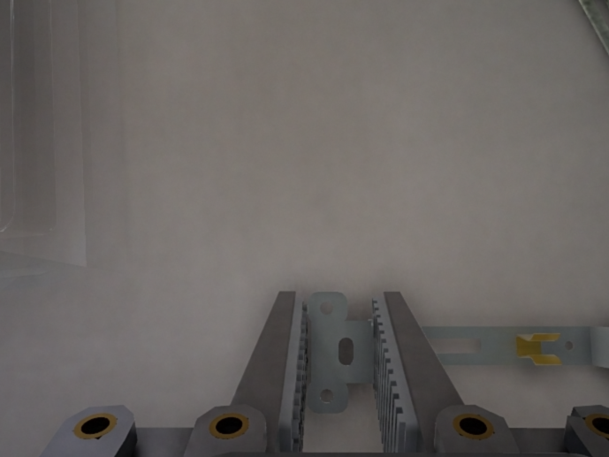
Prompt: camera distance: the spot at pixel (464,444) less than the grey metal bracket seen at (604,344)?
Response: Yes

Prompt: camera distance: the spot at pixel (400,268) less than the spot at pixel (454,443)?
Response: No

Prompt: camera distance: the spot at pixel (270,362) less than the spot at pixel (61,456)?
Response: No

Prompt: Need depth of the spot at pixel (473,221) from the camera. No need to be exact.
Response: 0.16 m

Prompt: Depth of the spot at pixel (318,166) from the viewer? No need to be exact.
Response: 0.16 m

